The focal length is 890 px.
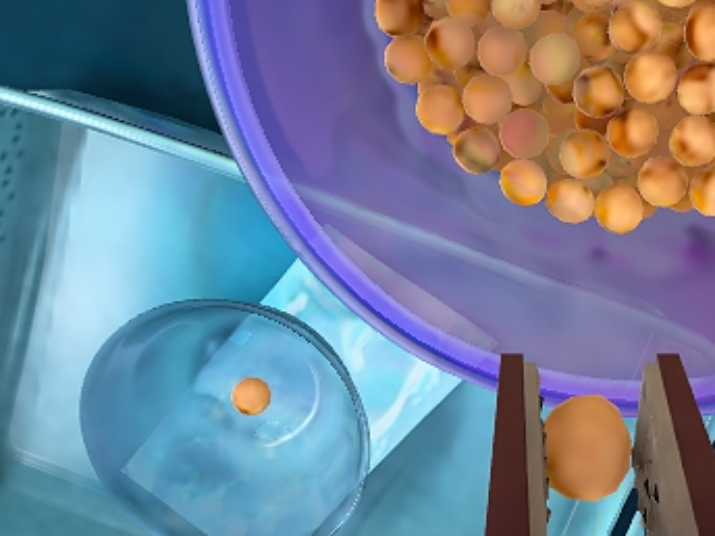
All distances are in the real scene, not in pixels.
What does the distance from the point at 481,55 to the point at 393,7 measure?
0.034 m

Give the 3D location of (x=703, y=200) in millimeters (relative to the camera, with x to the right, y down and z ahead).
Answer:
(116, -23, 285)

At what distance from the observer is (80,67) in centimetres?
40.6

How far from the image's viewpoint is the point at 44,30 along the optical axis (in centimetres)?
40.4

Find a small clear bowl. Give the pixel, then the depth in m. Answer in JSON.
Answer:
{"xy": [156, 474], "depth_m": 0.420}

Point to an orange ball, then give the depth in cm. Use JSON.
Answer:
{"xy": [576, 431], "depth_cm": 13.8}

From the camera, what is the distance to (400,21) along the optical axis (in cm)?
30.4

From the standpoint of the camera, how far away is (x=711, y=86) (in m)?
0.273

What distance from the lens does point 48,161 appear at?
42.0 centimetres

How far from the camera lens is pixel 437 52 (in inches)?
11.88

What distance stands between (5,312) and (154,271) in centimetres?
7.3

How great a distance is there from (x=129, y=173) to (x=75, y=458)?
6.00 inches

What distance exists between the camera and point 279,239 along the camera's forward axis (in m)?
0.411

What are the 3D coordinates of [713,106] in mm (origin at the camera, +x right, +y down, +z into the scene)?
(117, -53, 277)

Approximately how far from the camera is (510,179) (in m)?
0.309
